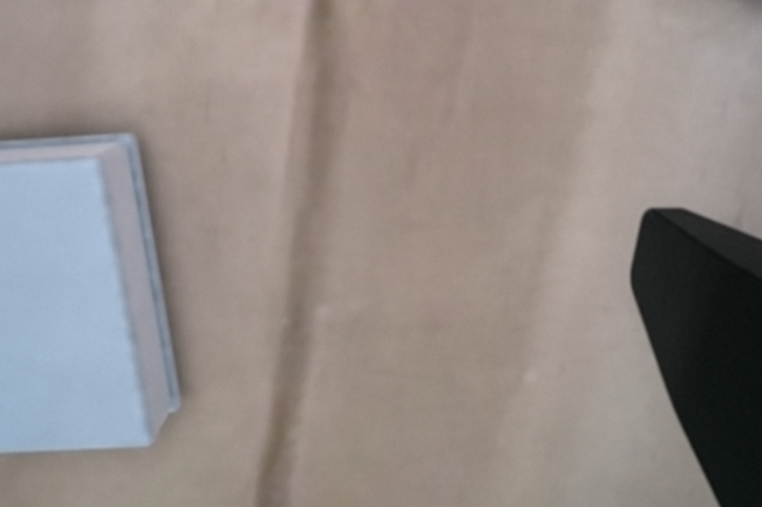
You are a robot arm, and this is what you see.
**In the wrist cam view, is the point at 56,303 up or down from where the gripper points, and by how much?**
down by 2.9 centimetres

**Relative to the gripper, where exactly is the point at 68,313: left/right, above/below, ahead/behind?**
left by 4.1 centimetres / down by 3.1 centimetres / forward by 3.0 centimetres

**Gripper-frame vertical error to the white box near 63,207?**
down by 1.2 centimetres

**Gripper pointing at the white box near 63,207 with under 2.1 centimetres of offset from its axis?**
no

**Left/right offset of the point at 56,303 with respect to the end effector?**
left by 4.3 centimetres

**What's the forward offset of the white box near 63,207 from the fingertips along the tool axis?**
3.3 centimetres

